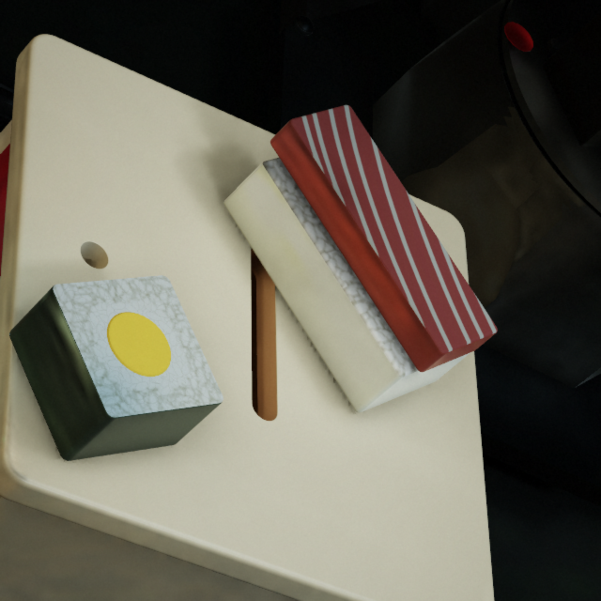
1. How far does the camera sit from the toy sushi block at pixel [150, 362]?
23 inches.
2. What depth does the camera see the spot at [461, 72] at?
32 inches.
3. Compare the depth of the spot at [64, 23] and the spot at [29, 494]; which is closer to the camera?
The spot at [29, 494].
4. What's the distance to the spot at [397, 311] from the camera position?
25 inches.
5. Estimate the camera's range to the spot at [148, 575].
24 inches.
6. Is it the spot at [513, 155] or the spot at [53, 177] that's closer to the camera?
The spot at [53, 177].
7. Between the spot at [64, 23] and the toy sushi block at pixel [150, 362], how far is it?
11 inches.
8. How far are the spot at [397, 311] and the spot at [461, 72] from each other?
8 inches.
